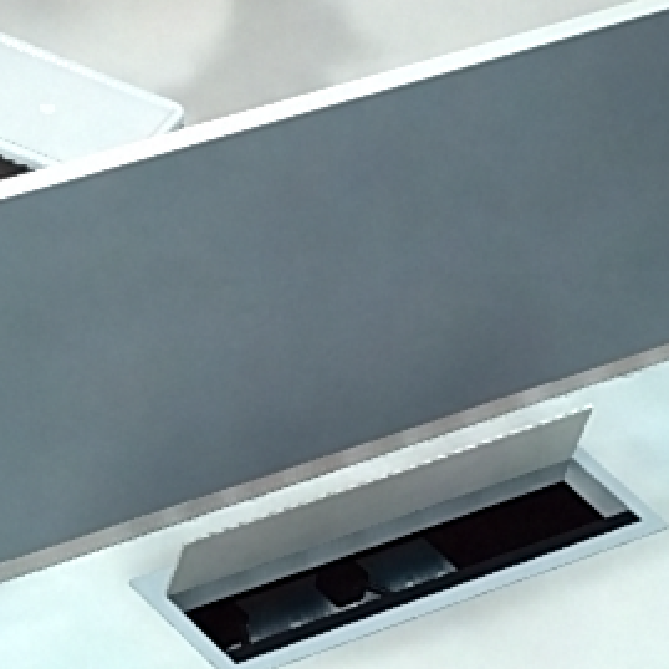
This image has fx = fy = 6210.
[INFO] point 55,249 depth (from camera): 4.04m.
[INFO] point 346,660 to point 640,155 dist: 0.45m.
[INFO] viewer distance to point 36,603: 4.20m.
[INFO] estimated depth of point 458,635: 4.26m.
[INFO] depth at point 239,381: 4.25m.
